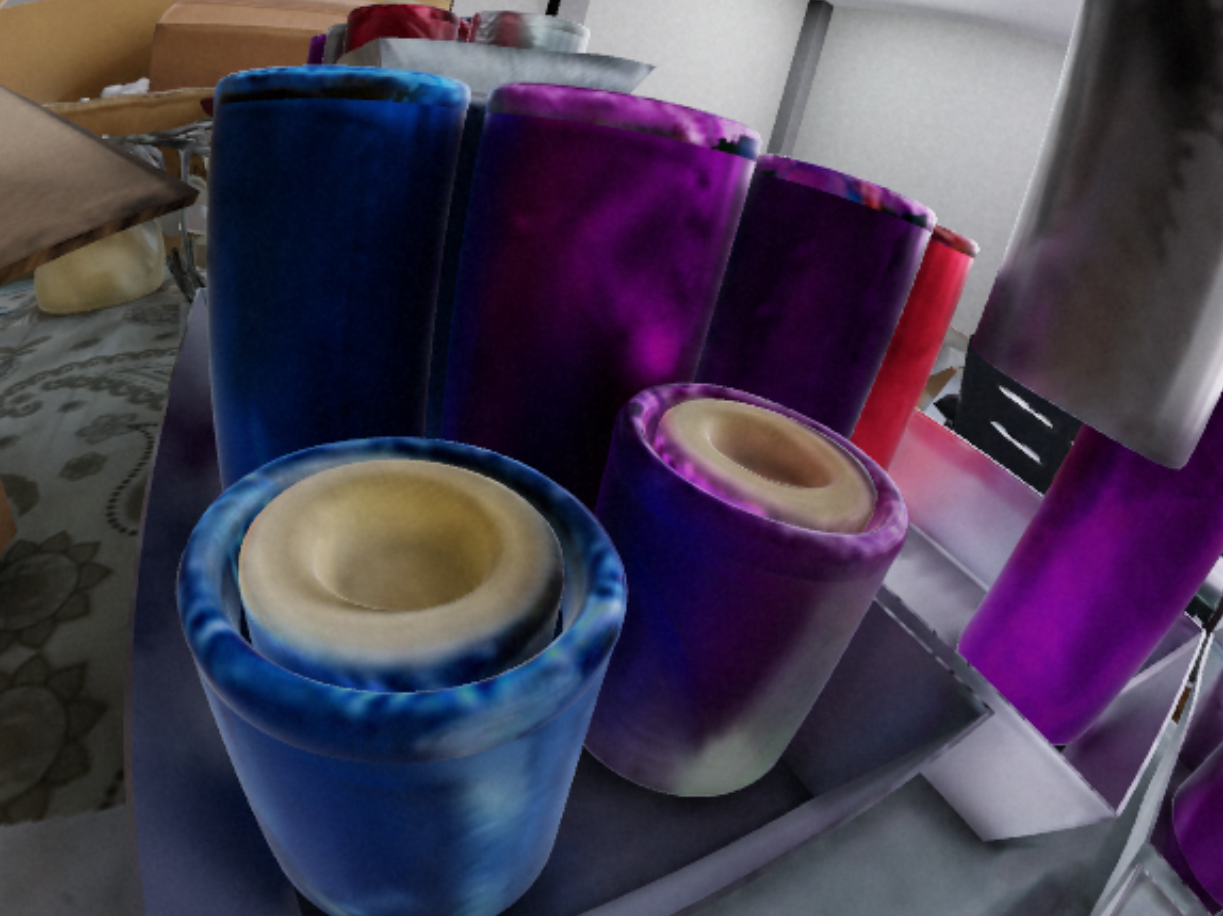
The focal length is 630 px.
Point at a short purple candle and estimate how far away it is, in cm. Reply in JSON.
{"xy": [742, 554], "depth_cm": 8.0}
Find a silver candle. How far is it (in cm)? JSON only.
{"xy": [1175, 295], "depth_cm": 6.6}
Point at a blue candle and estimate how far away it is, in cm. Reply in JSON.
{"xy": [335, 224], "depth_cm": 8.8}
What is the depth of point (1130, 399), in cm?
7.7
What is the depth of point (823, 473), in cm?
10.1
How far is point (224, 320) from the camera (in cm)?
9.5
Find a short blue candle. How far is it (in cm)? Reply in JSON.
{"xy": [422, 682], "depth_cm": 5.4}
